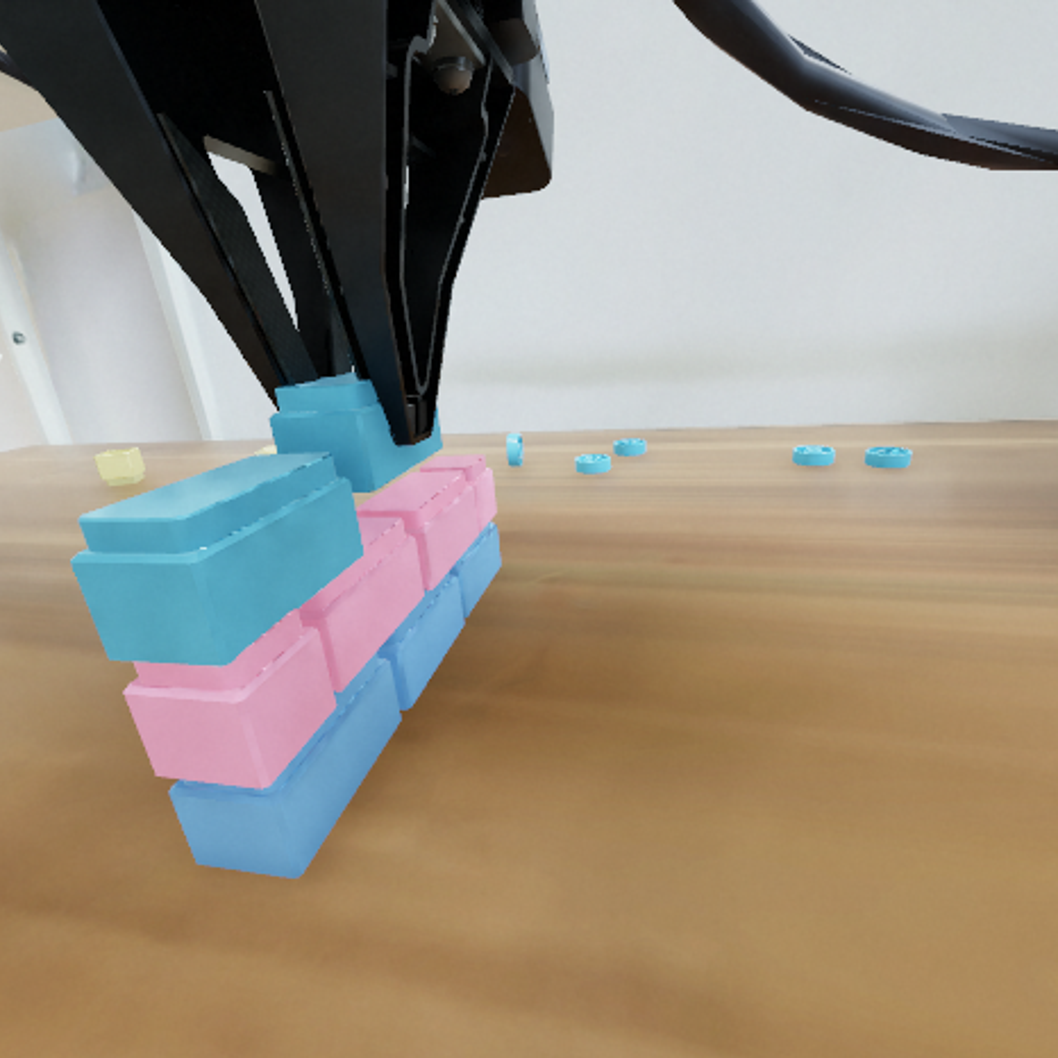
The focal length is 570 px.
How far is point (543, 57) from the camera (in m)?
0.17
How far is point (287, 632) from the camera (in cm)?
8.9
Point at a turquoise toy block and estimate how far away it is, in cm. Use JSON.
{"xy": [257, 532], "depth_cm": 8.2}
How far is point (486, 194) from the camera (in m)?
0.18
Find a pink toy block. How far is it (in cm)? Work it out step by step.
Location: (441, 507)
Edge pixels: (398, 481), (464, 551)
Apparent size = √((464 − 398)² + (551 − 481)²) = 96 px
True size ≈ 2.7 cm
Distance = focal length × true size ÷ apparent size = 570 × 2.7 ÷ 96 = 16.0 cm
